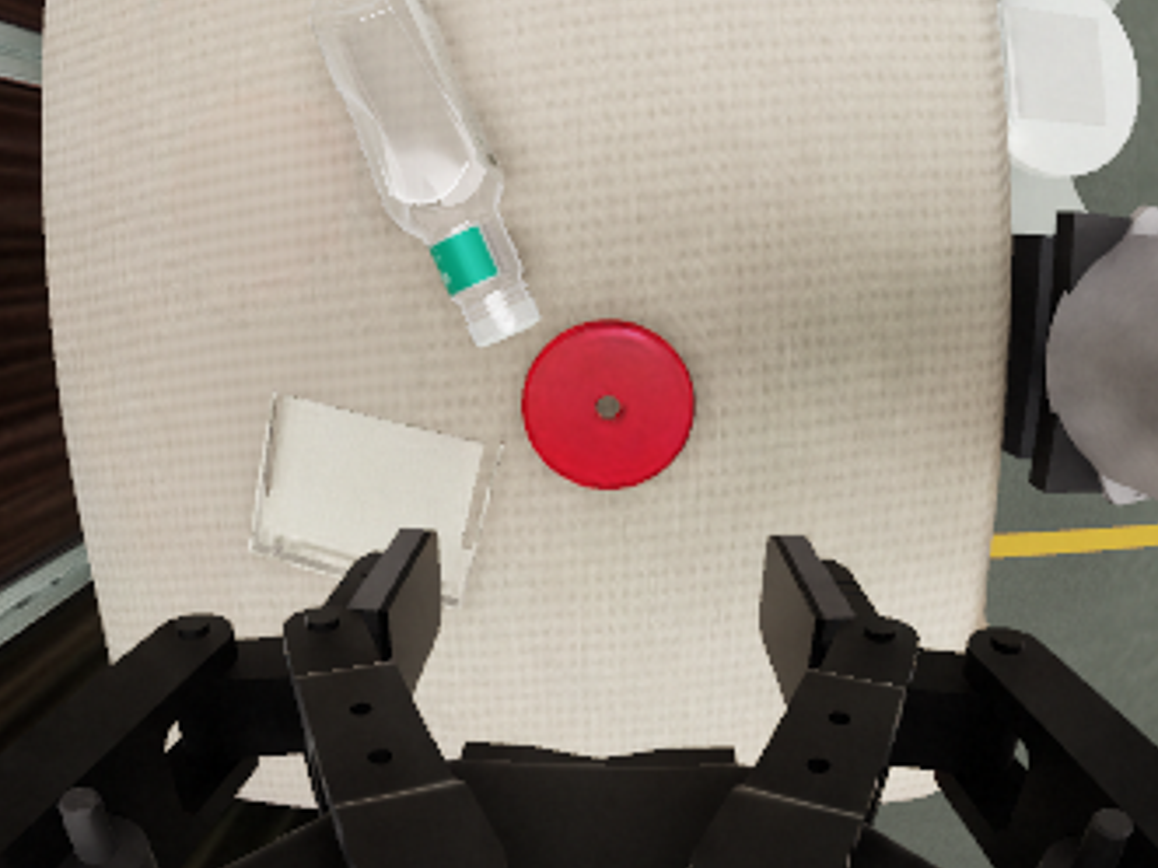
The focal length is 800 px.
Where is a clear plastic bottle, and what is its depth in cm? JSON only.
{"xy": [355, 15], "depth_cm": 36.5}
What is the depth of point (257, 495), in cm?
46.3
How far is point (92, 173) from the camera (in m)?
0.449
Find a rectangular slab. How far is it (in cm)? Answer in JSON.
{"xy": [348, 491], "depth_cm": 46.6}
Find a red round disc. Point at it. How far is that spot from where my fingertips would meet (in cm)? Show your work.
Where the fingertips would meet: at (601, 582), depth ≈ 15.0 cm
Red round disc: at (561, 407), depth ≈ 44.1 cm
Ahead = object depth - fingertip depth = 44.1 - 15.0 = 29.1 cm
Right of the fingertips ≈ -0.7 cm
Down from the fingertips ≈ -1.9 cm
Distance = √(ahead² + right² + down²) = √(29.1² + (-0.7)² + (-1.9)²) = 29.2 cm
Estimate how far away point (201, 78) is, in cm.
43.5
